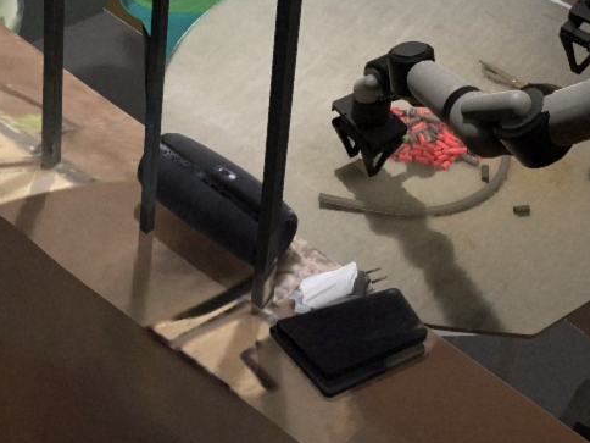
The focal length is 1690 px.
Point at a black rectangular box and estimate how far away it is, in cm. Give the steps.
Position in the image: (328, 328)
Edges: (296, 352), (419, 317)
Size in the image = √((419 − 296)² + (352 − 317)²) = 128 px
Physical size ≈ 16.2 cm
Distance = focal length × physical size ÷ size in the image = 1690 × 16.2 ÷ 128 = 213.9 cm
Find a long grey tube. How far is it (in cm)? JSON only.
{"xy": [400, 210], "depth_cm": 242.6}
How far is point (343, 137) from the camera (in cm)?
245.6
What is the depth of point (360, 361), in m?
2.021
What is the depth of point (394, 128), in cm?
240.2
